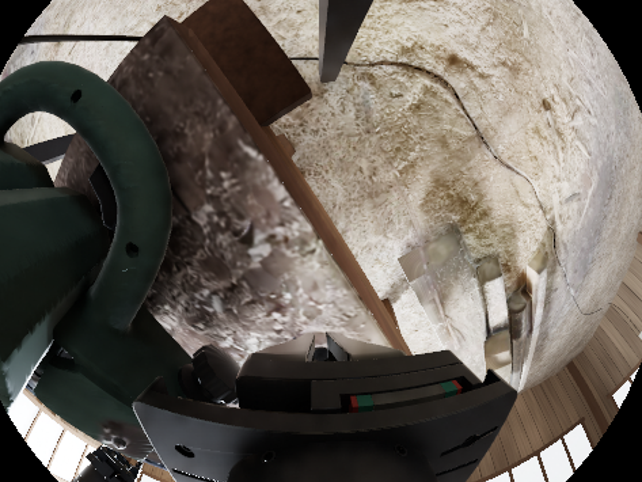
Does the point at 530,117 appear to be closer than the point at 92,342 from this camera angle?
No

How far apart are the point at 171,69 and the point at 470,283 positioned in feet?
3.448

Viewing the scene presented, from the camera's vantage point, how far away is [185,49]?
8.0 centimetres

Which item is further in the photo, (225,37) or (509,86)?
(509,86)

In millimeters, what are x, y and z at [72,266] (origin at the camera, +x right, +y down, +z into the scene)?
(-117, 13, 71)

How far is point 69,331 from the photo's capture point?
6.0 centimetres

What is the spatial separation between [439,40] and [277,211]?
901mm

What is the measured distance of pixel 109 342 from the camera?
0.082 m

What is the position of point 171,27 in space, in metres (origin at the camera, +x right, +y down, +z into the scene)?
(-0.075, -0.109, 0.072)

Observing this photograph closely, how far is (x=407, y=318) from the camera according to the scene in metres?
1.157

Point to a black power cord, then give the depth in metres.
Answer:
(124, 38), 0.160 metres

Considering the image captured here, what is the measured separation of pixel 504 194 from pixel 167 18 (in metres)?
1.175

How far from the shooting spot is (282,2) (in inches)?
20.12

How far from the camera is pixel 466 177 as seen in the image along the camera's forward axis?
822 mm

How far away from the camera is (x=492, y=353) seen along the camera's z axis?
3.164 ft

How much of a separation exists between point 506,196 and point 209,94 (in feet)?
3.797

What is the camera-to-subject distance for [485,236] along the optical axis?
95.3cm

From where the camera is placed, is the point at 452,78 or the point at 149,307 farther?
the point at 452,78
